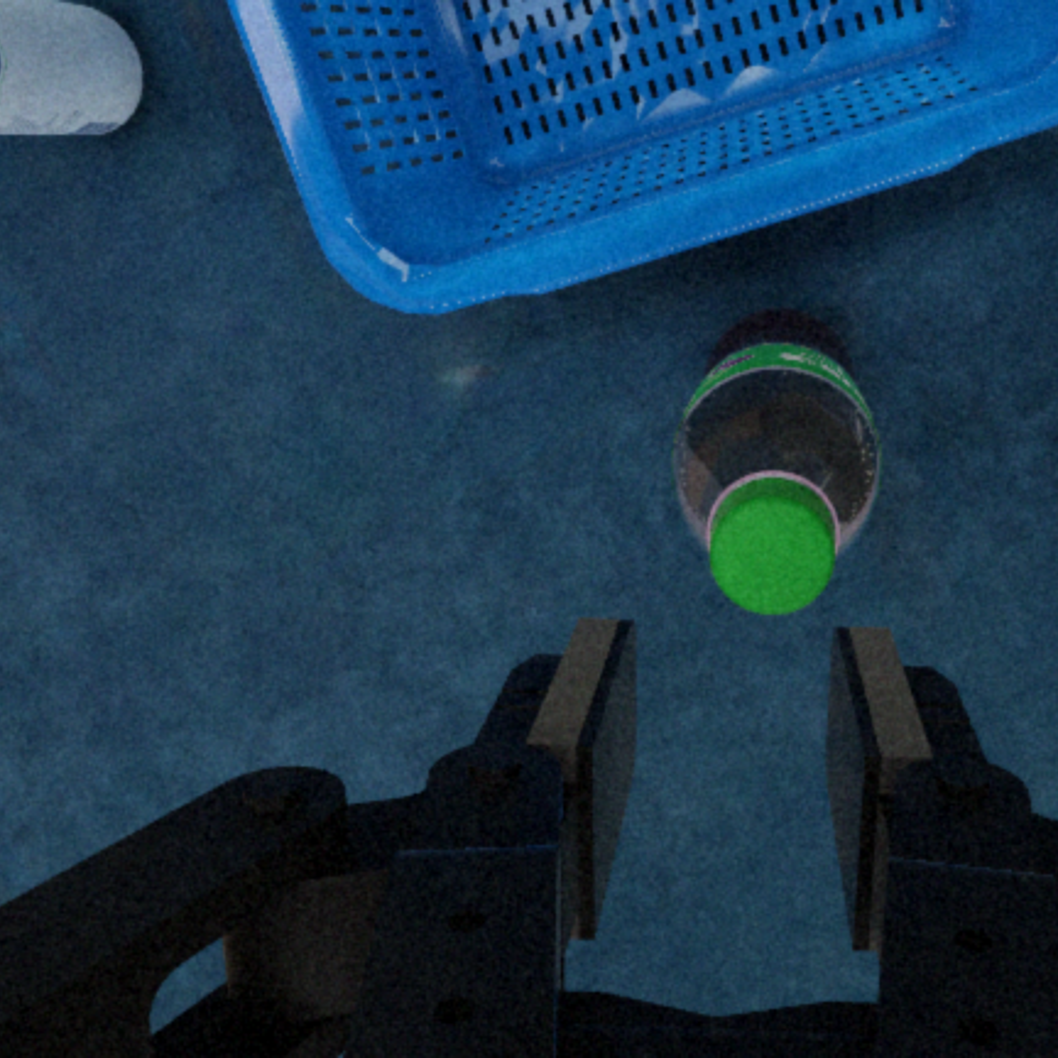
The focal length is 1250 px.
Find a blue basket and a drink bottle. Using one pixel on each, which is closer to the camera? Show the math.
Blue basket: at (432, 204), depth ≈ 45.3 cm
Drink bottle: at (814, 422), depth ≈ 33.6 cm
Comparison: 33.6 < 45.3
Closer: drink bottle
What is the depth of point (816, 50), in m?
0.478
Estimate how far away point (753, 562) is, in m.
0.292
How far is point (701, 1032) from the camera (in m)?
0.083
